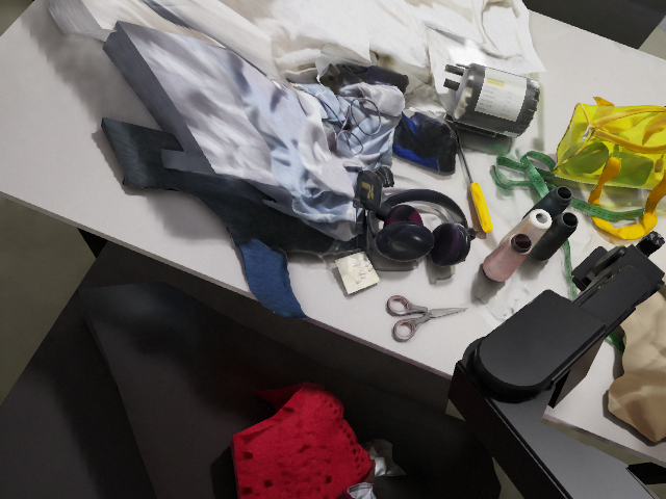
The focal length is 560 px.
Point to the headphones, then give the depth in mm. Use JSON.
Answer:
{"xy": [409, 235], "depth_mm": 946}

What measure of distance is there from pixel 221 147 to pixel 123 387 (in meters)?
0.490

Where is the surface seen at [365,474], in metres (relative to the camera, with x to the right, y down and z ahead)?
(0.060, 0.411, 1.024)

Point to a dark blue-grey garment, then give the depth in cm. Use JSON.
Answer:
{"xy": [236, 203], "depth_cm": 97.8}

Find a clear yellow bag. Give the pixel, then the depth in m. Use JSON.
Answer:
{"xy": [628, 162], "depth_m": 1.052}

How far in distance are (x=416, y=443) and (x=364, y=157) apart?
61.4 cm

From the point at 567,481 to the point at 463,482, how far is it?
2.241ft

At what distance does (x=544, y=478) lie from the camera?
1.722ft

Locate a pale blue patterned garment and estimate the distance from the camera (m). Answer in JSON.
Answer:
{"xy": [265, 145], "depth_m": 0.907}

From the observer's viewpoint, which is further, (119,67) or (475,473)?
(475,473)

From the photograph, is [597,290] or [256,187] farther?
[256,187]

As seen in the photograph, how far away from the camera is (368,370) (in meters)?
1.280

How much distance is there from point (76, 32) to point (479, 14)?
34.06 inches

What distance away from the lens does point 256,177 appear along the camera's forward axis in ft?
2.944

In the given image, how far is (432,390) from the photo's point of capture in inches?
50.33

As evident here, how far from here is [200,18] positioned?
1.035m

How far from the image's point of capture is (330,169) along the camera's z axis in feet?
3.040

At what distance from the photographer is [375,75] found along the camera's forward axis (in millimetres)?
1025

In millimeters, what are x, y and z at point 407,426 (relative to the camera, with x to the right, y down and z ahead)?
(159, 379, 1201)

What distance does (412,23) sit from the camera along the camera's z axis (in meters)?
1.112

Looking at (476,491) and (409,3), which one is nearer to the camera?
(476,491)
